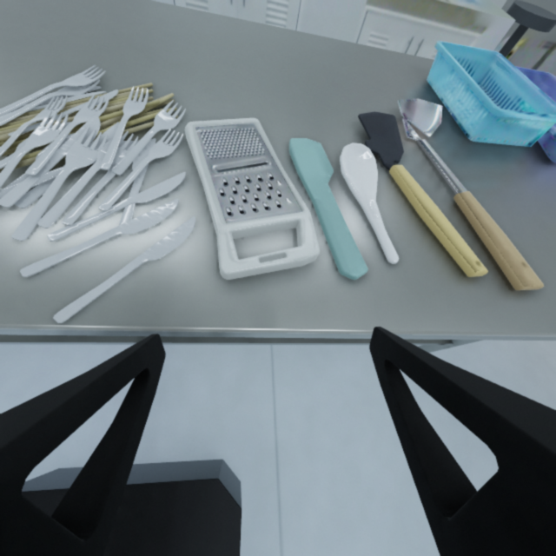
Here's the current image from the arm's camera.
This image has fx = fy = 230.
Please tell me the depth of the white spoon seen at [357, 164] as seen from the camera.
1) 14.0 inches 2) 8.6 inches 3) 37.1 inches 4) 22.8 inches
1
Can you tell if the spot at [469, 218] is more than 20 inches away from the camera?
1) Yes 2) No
2
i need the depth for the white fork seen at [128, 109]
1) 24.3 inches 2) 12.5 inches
2
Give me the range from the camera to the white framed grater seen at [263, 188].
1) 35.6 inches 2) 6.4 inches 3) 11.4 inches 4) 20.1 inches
3
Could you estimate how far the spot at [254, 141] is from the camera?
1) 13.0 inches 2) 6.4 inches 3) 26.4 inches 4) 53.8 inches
1
